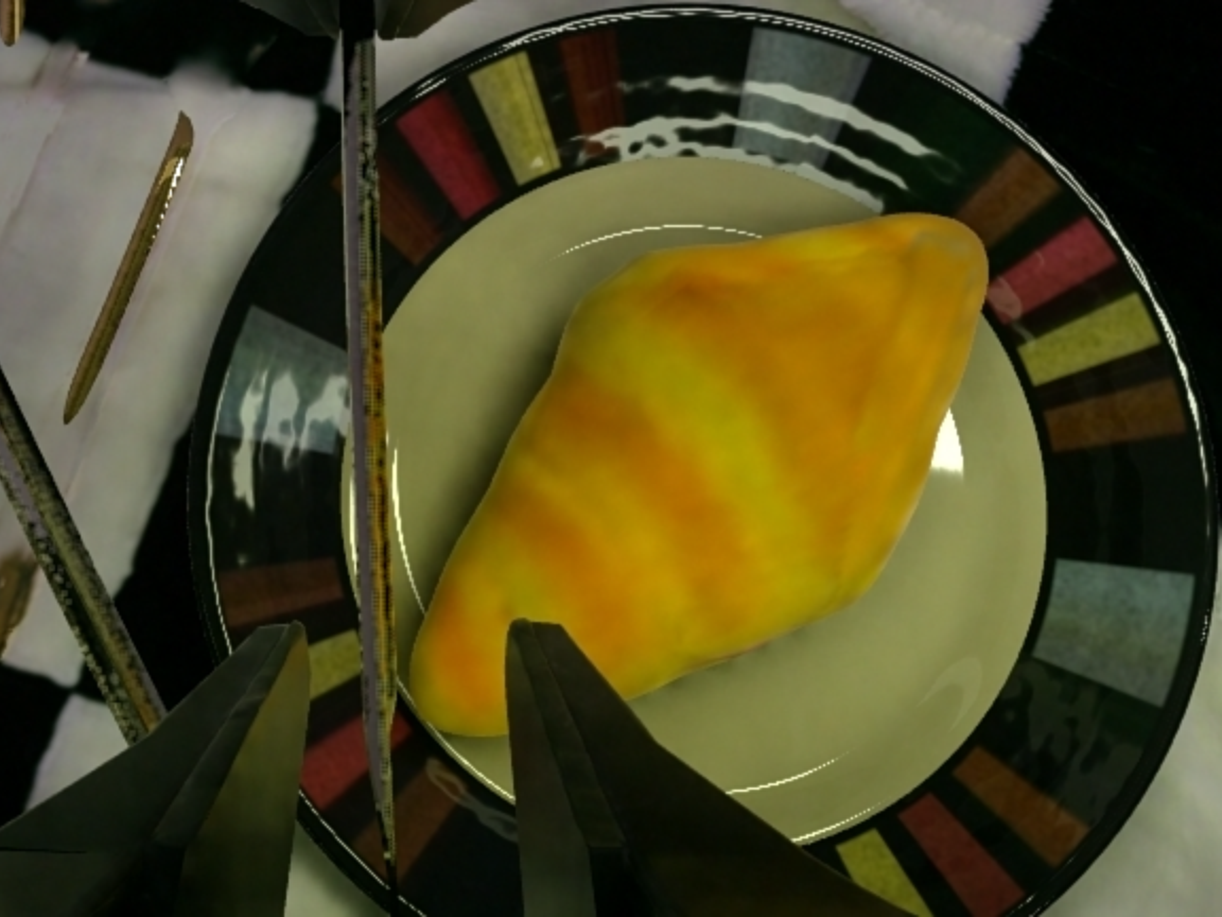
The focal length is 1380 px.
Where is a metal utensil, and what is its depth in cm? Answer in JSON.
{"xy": [121, 285], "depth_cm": 32.6}
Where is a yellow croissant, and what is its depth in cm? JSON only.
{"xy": [790, 398], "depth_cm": 26.8}
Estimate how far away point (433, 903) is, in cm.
28.8
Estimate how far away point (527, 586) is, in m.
0.278
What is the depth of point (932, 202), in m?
0.319
